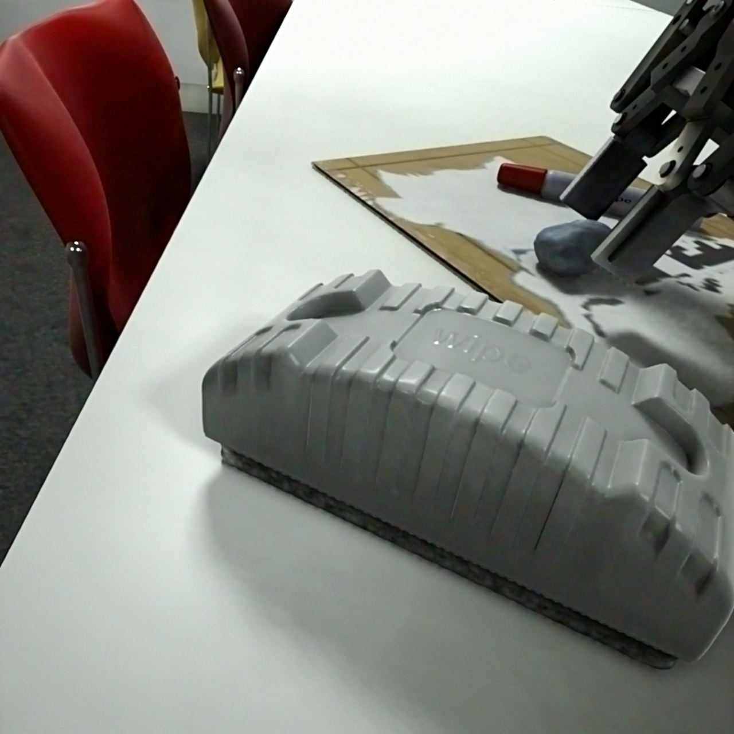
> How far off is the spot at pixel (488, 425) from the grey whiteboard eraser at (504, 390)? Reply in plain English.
The real-world distance between the grey whiteboard eraser at (504, 390) and the spot at pixel (488, 425) is approximately 1.4 cm.
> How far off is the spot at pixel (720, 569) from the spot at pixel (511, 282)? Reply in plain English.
The real-world distance between the spot at pixel (511, 282) and the spot at pixel (720, 569) is approximately 18.7 cm.
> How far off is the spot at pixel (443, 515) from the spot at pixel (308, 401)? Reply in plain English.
The real-world distance between the spot at pixel (308, 401) and the spot at pixel (443, 515) is approximately 4.4 cm.
